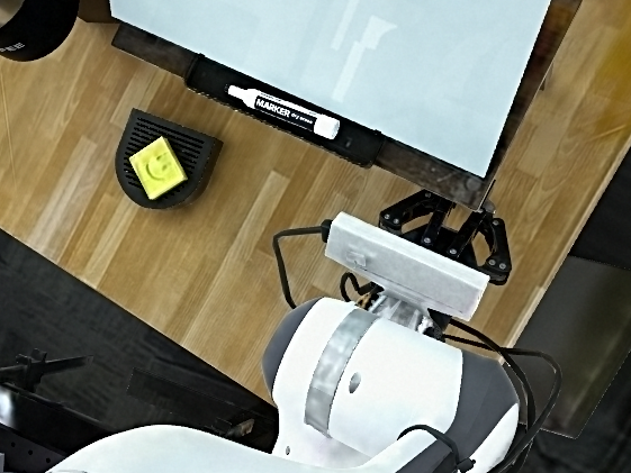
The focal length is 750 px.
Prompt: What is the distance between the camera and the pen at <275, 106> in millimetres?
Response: 679 mm

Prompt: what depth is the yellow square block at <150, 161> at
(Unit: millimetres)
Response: 899 mm

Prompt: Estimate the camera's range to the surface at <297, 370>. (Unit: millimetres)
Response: 519 mm

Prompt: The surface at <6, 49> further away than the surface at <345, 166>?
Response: No

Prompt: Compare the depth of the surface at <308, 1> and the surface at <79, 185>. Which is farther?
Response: The surface at <79, 185>

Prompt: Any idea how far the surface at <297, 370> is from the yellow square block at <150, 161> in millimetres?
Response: 462 mm

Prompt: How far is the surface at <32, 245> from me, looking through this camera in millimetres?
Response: 982 mm

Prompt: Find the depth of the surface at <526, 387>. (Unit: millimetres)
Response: 592 mm

